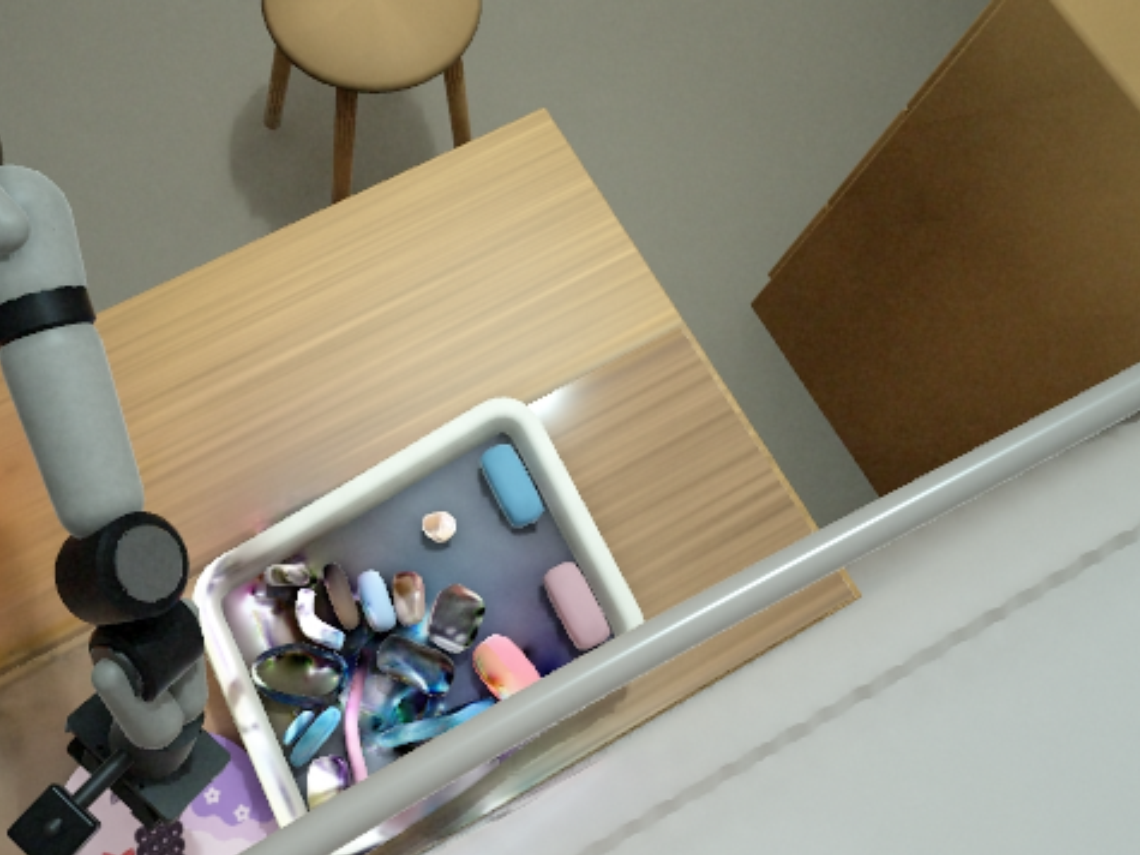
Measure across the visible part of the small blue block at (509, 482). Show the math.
True size ~ 7.3 cm
Edge pixels: (492, 446), (530, 523)
Size in pixels = sqrt((530 - 492)**2 + (523 - 446)**2) = 86 px
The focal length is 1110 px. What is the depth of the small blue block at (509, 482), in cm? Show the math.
Depth = focal length * true size / size in pixels = 1110 * 7.3 / 86 = 94.2 cm
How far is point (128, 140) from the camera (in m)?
1.99
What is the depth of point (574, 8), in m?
2.11
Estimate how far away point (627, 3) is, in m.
2.12
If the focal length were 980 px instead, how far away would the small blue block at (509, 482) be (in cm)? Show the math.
Depth = focal length * true size / size in pixels = 980 * 7.3 / 86 = 83.2 cm
